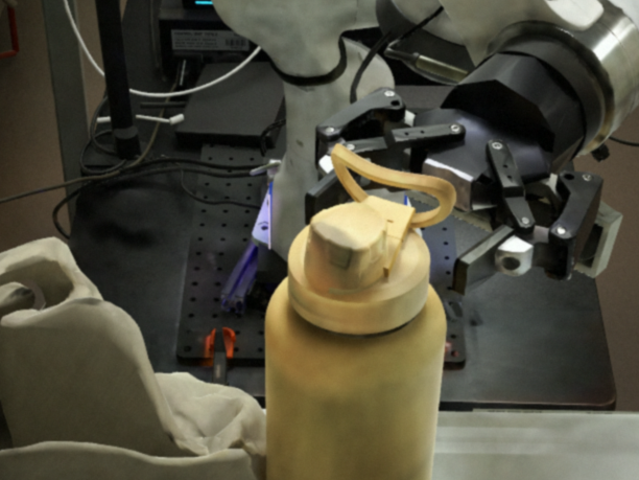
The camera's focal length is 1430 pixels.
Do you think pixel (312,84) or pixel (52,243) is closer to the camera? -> pixel (52,243)
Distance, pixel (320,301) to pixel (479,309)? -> roughly 912 mm
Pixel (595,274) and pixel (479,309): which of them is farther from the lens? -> pixel (479,309)
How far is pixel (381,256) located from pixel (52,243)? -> roughly 201 mm
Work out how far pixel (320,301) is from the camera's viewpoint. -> roughly 667 mm
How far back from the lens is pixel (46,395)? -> roughly 721 mm
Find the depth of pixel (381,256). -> roughly 664 mm
